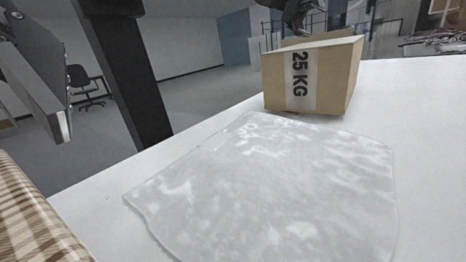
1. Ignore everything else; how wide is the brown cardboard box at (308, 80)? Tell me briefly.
About 0.187 meters.
